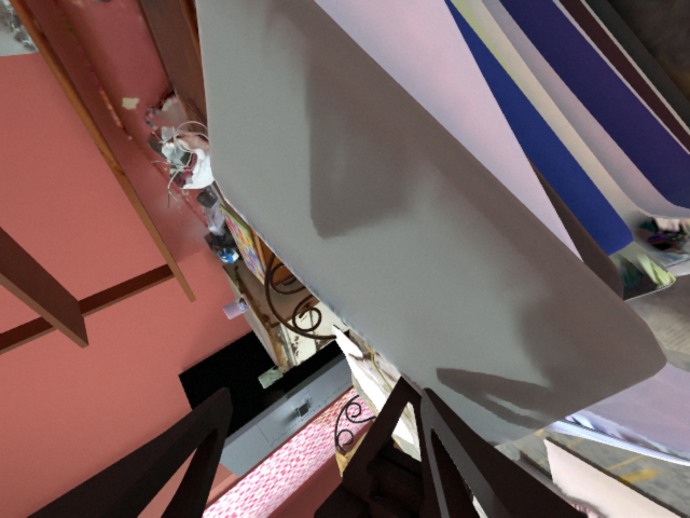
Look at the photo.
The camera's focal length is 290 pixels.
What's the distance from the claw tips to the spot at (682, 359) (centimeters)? approx. 34.0cm
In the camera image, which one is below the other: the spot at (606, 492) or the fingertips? the spot at (606, 492)
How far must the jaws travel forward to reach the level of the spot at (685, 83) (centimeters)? approx. 12.6cm
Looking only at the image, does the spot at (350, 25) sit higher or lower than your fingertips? higher
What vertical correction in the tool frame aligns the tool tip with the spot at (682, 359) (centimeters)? down 7.6cm
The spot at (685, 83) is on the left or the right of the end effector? right
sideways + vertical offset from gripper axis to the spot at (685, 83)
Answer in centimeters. right 23.4cm, then up 14.1cm
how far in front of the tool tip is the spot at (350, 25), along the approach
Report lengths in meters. approx. 0.010m
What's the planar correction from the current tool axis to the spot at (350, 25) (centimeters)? right 1.0cm, then up 13.7cm
